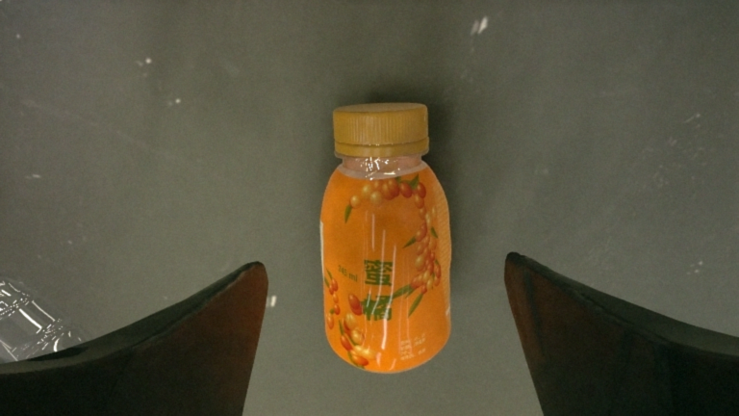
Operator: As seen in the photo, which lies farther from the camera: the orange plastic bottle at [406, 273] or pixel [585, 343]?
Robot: orange plastic bottle at [406, 273]
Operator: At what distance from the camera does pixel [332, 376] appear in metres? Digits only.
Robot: 0.268
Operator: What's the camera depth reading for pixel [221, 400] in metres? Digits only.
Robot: 0.109
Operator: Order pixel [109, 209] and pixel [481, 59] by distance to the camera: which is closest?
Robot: pixel [481, 59]
